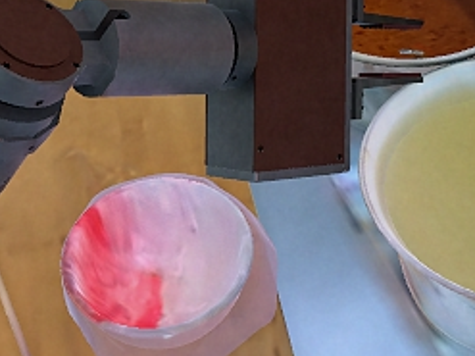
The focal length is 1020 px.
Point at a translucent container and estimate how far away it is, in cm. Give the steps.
Pixel: (125, 291)
Edge pixels: (79, 325), (257, 218)
Size in pixels = √((257 - 79)² + (325 - 218)²) = 208 px
True size ≈ 14.3 cm
Depth = focal length · true size / size in pixels = 1020 · 14.3 / 208 = 70.1 cm
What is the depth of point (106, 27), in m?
0.524
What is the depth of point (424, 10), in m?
0.881
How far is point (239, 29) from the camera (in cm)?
56.9
